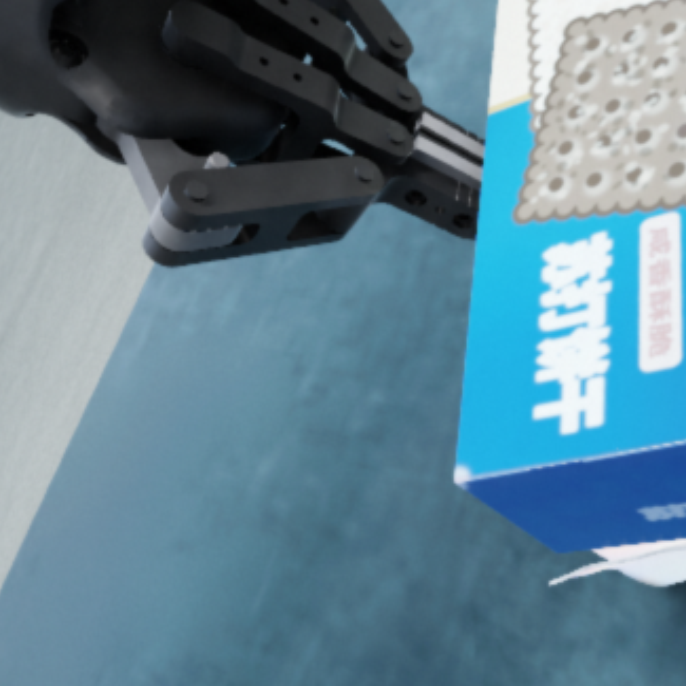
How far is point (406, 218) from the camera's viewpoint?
1.821 feet

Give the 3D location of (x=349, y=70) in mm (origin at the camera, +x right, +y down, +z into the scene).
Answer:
(3, -74, 280)

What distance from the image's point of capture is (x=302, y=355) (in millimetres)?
569

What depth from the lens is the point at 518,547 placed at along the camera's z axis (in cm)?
41.4

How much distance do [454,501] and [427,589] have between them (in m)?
0.043

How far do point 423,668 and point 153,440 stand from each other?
0.900 ft

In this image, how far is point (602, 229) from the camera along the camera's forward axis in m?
0.239

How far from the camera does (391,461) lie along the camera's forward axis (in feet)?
1.601

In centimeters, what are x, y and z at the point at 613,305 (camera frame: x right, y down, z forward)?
(6.4, -0.9, 22.5)

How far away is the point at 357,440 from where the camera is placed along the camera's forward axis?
0.511 m

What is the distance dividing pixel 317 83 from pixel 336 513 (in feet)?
0.919

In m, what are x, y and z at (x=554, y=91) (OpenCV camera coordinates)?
(0.060, -0.071, 0.275)

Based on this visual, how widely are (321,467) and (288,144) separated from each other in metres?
0.272

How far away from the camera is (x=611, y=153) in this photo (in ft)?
0.819

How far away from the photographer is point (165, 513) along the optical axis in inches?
23.56

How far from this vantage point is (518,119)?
11.01 inches
